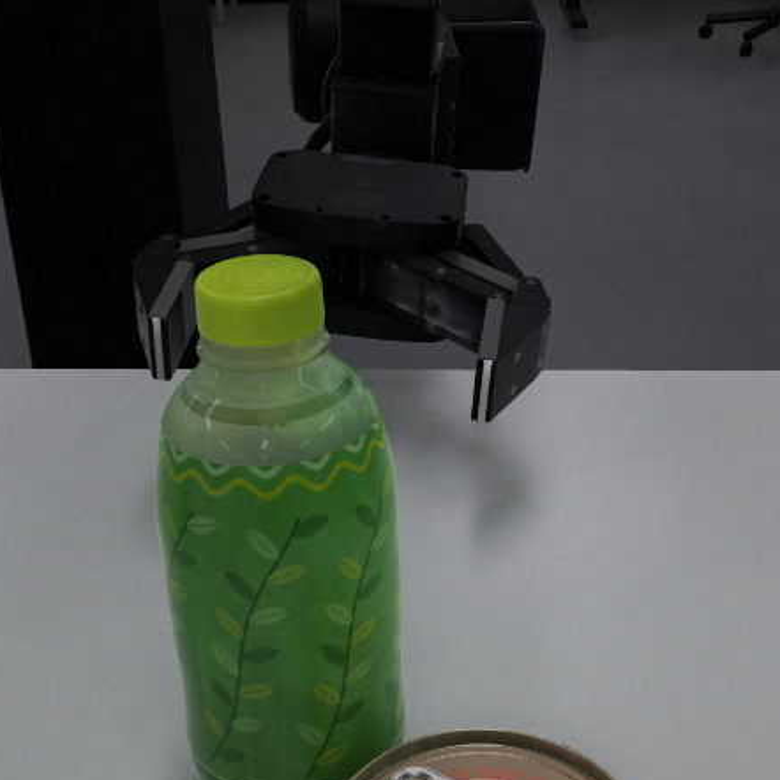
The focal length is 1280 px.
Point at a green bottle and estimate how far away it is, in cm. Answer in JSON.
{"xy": [267, 537], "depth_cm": 29.5}
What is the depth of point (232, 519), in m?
0.29
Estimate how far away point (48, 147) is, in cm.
101.4
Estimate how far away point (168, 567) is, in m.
0.32
